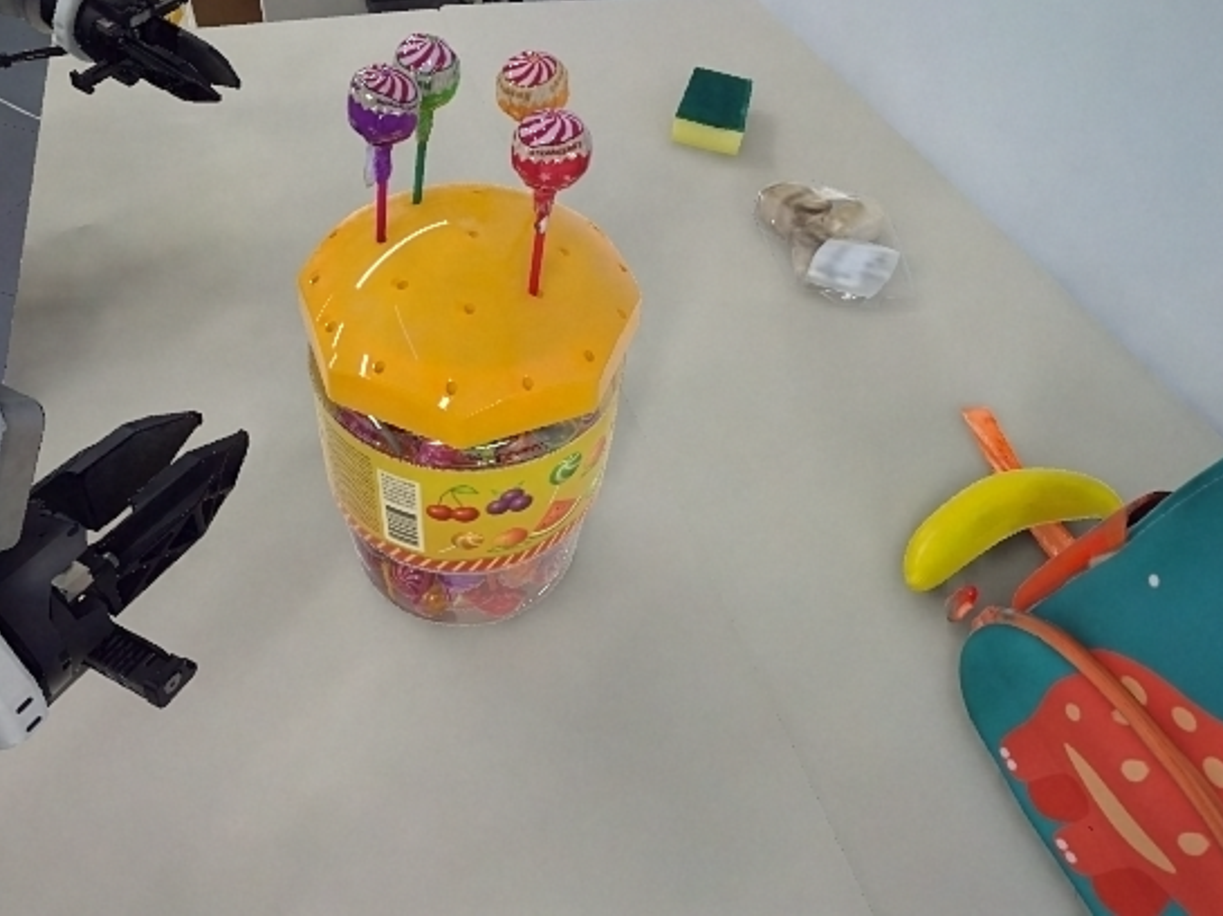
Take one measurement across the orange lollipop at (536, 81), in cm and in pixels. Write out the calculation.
Actual span ~ 2.8 cm
Opposite edges: (496, 94), (567, 72)
Span in the image = sqrt((567 - 496)**2 + (94 - 72)**2) = 74 px
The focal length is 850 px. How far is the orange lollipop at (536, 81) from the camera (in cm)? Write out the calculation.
Depth = focal length * actual span / span in the image = 850 * 2.8 / 74 = 32.2 cm
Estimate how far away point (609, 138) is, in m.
0.835
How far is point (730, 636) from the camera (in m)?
0.489
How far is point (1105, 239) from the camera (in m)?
0.686
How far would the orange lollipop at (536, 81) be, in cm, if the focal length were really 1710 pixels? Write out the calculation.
Depth = focal length * actual span / span in the image = 1710 * 2.8 / 74 = 64.7 cm
